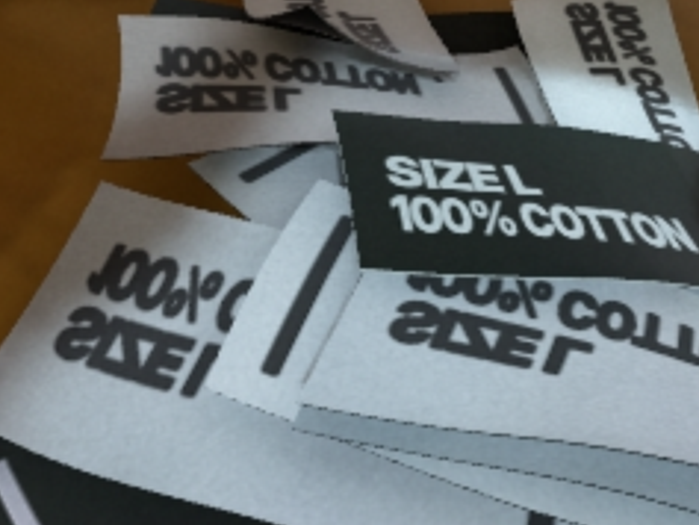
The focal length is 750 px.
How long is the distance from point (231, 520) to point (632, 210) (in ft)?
0.263

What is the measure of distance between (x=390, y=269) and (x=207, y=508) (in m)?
0.042

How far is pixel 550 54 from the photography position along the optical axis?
0.543 ft

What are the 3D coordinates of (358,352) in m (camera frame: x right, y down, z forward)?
(0.002, 0.012, 0.101)

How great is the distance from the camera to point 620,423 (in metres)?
0.089

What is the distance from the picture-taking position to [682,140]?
0.512ft

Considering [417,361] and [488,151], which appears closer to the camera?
[417,361]

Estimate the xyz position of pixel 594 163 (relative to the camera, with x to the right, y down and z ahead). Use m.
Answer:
(0.046, -0.018, 0.134)

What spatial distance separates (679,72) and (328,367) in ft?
0.408

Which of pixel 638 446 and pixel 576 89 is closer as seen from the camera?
pixel 638 446

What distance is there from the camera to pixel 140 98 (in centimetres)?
15.2

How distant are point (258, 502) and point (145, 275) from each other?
0.141 feet

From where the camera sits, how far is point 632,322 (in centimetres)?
10.3

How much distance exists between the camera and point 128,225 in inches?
5.16

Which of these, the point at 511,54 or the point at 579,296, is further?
the point at 511,54

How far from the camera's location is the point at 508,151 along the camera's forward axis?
0.435ft

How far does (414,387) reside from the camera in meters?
0.097

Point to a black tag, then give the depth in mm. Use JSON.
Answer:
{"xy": [653, 228], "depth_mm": 120}
